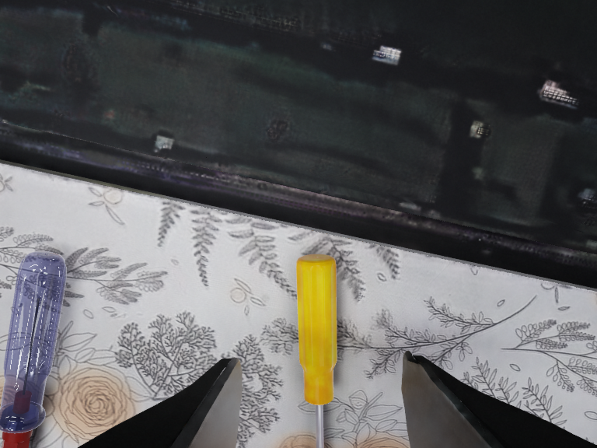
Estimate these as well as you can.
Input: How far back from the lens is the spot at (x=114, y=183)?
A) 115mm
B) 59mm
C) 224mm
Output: C
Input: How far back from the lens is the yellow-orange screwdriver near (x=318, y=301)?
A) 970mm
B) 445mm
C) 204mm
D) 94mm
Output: C
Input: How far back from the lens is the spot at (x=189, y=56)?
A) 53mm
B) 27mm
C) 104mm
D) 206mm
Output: D
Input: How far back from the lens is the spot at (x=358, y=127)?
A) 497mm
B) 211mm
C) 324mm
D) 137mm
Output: B
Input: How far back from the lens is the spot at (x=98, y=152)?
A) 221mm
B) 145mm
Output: A
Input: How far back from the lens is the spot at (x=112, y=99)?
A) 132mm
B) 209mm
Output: B
